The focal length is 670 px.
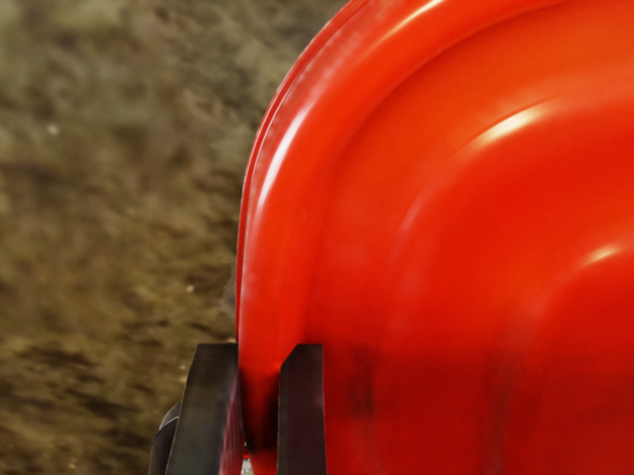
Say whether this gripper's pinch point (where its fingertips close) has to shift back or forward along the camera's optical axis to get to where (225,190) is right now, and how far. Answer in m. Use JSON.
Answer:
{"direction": "forward", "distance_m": 0.149}

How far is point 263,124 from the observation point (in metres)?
0.087

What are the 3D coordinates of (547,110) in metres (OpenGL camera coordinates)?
(0.029, 0.016, -0.084)

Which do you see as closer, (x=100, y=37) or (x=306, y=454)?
(x=306, y=454)

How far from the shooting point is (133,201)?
26.7 centimetres

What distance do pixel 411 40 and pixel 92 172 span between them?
0.210 metres

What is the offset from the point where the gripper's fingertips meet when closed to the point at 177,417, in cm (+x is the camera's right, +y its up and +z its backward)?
(-5.5, -5.8, -19.6)

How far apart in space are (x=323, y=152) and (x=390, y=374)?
4.6cm

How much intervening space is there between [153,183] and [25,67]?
0.061 m

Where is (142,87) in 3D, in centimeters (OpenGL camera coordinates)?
(-6.2, 5.3, -23.9)

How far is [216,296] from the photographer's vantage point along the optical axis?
295 mm

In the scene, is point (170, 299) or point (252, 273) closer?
point (252, 273)

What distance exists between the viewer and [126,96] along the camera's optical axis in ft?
0.792

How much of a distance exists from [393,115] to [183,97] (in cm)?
16.9

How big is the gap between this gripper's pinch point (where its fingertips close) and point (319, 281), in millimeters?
24

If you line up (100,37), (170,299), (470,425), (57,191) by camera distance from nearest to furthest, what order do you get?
1. (470,425)
2. (100,37)
3. (57,191)
4. (170,299)

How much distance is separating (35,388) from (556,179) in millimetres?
305

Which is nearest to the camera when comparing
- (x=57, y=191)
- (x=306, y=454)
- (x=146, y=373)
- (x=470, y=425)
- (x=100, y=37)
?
(x=306, y=454)

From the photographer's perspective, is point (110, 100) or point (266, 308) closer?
point (266, 308)

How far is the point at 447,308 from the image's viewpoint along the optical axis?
101 mm

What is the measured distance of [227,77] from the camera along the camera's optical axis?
237 mm

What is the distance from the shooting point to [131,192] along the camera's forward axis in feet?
0.867

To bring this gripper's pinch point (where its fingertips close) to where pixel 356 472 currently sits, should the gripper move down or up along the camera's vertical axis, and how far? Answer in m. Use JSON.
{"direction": "down", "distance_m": 0.020}

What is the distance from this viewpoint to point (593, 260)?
9.4cm

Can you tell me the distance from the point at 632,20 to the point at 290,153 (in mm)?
44

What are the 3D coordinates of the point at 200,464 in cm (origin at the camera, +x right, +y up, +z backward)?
(-1.5, -3.0, -8.8)

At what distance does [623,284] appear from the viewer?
0.094 m
